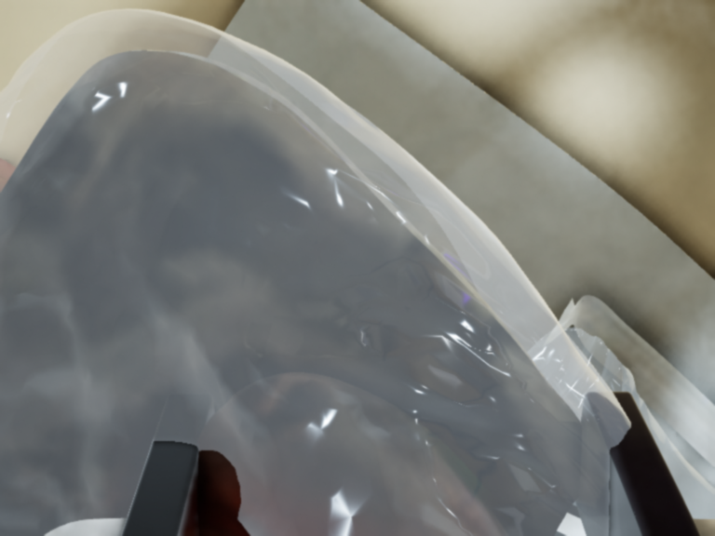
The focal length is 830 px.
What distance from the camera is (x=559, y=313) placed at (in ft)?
1.03

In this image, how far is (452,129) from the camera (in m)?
0.29

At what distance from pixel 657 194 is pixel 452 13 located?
0.10 m

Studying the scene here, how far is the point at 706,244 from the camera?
301 millimetres

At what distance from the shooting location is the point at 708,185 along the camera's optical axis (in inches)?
11.49

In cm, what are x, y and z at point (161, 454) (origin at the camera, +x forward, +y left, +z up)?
(11.7, 2.8, -2.6)

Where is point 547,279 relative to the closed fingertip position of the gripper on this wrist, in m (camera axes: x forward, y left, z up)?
(0.169, -0.065, 0.022)

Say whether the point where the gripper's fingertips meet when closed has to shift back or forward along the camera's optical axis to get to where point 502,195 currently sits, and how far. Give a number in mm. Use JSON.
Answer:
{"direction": "forward", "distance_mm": 157}

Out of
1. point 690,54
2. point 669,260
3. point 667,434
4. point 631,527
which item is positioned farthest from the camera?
point 667,434

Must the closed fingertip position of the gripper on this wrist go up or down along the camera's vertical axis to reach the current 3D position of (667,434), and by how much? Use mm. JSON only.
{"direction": "down", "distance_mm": 40}

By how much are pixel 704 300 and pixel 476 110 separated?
0.361 ft

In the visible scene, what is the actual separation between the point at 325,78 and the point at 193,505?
20.4 cm

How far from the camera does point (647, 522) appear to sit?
10.5 cm

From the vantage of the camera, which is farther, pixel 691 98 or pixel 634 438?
pixel 691 98

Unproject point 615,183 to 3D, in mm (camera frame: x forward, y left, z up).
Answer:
(297, -93, 30)

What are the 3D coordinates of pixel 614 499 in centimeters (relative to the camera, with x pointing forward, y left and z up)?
(11.6, -3.6, -3.2)

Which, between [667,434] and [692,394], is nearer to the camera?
[692,394]

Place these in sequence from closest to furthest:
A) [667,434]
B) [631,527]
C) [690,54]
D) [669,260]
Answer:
[631,527] → [690,54] → [669,260] → [667,434]

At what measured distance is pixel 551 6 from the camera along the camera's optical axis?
277 mm

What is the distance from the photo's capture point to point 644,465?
0.12 meters

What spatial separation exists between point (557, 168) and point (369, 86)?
72 millimetres

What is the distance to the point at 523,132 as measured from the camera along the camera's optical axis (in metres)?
0.29

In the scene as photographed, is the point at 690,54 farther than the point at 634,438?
Yes

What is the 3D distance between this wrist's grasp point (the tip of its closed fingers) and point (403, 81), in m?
0.17

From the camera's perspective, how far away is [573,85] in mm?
286

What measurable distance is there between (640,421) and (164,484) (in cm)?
7.0

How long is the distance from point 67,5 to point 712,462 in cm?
29.6
